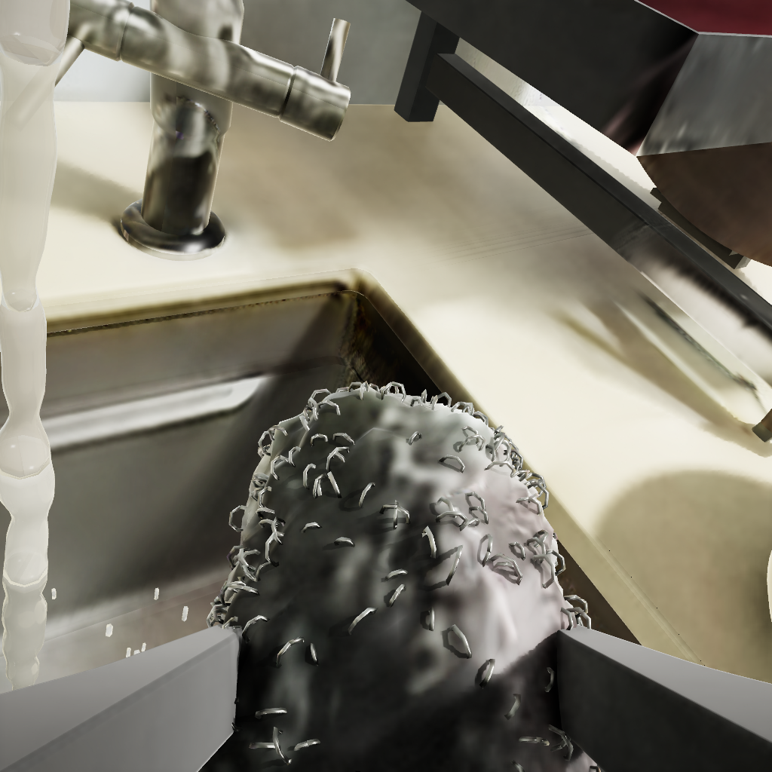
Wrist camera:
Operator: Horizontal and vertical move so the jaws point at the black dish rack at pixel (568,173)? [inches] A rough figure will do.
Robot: right by 3 inches, then up by 3 inches
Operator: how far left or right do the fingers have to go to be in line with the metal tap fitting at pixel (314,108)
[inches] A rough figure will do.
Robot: left by 1 inch
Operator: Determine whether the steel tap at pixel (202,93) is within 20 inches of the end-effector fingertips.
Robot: yes
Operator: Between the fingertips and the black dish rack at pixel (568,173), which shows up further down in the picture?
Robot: the fingertips
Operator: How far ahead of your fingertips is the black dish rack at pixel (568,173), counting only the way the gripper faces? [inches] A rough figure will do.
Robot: 11 inches
